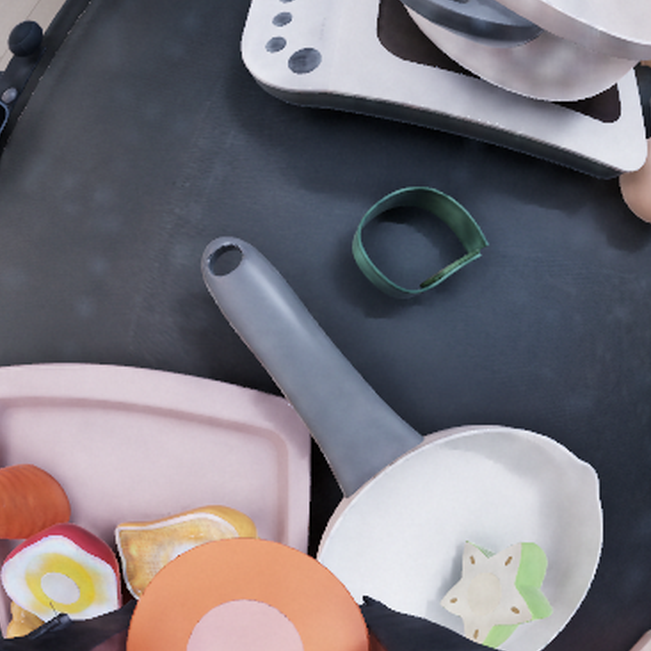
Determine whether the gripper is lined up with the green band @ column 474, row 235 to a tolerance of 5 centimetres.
No.
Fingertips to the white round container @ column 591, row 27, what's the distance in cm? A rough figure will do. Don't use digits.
Sixteen centimetres.
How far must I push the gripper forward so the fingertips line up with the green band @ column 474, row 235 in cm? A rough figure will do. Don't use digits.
Ten centimetres.
